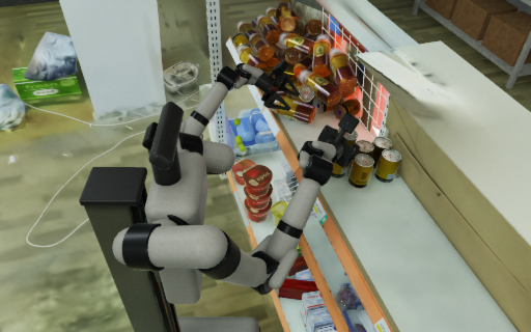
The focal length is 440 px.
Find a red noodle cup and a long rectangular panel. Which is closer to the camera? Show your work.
Red noodle cup: pixel (255, 203), depth ≈ 216.9 cm
Long rectangular panel: pixel (439, 140), depth ≈ 97.5 cm
Compare the depths: 97.5 < 216.9
Closer: long rectangular panel
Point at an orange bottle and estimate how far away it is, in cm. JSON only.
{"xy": [323, 45], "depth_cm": 170.3}
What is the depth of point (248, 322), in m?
1.85
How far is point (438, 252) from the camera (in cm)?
123.5
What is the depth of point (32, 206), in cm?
254.0
